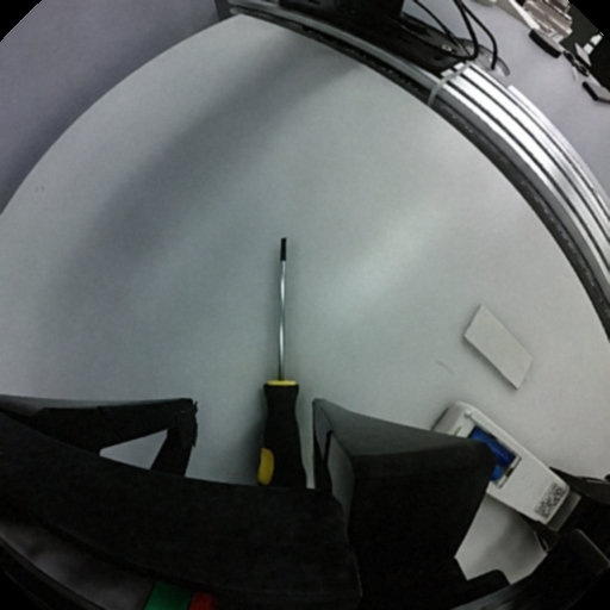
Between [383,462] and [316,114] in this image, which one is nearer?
[383,462]

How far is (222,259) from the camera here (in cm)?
15.0

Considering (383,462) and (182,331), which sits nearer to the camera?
(383,462)

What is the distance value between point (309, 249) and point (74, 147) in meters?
0.25

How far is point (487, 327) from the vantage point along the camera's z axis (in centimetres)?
14.3

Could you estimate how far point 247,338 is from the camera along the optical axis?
0.14 meters

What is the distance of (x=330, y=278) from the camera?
0.15 meters

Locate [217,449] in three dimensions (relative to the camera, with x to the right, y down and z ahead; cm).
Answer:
(-5.0, 8.2, 13.7)

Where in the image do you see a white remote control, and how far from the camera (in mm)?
[526, 485], 111 mm

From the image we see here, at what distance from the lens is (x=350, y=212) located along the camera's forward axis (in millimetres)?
154

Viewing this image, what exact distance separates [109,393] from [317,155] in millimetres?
202

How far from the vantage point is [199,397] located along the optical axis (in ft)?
0.46

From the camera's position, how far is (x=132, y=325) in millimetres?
145

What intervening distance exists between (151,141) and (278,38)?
0.16m

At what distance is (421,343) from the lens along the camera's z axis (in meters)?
0.14

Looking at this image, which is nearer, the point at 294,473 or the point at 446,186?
the point at 294,473

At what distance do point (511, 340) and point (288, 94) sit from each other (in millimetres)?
232

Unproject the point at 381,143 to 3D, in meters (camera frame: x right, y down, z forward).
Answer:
(0.052, -0.109, 0.161)
